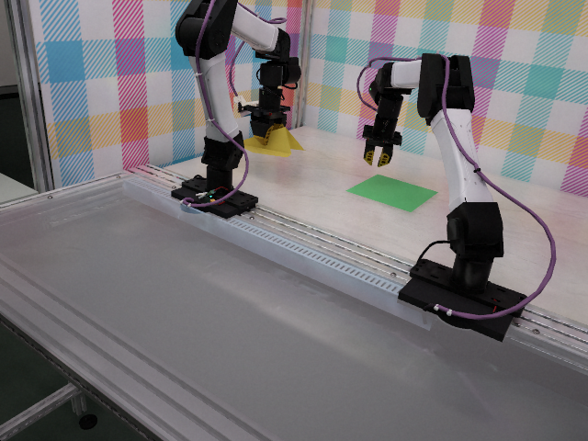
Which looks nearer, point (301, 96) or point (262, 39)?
point (262, 39)

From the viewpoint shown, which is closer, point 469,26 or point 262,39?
point 262,39

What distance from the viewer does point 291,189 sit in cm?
128.3

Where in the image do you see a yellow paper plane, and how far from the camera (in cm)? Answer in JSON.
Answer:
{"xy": [282, 135], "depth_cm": 123.9}

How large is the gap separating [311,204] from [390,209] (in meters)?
0.20

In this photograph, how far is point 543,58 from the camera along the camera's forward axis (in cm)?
138.5

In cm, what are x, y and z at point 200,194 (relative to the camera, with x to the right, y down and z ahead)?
(-21.5, -6.0, 111.6)

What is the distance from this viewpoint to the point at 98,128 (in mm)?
1213

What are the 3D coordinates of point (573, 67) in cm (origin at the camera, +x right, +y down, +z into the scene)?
(78.0, -42.6, 135.0)

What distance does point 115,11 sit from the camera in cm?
115.0

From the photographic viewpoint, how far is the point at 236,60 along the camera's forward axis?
1.54 metres

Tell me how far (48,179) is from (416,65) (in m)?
0.88

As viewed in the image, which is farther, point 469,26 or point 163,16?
point 469,26

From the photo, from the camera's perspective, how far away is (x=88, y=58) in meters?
1.13

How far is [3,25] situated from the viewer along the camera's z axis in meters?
2.19

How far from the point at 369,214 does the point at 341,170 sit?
0.31m

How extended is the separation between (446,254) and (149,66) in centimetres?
88.9

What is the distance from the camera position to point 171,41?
4.296ft
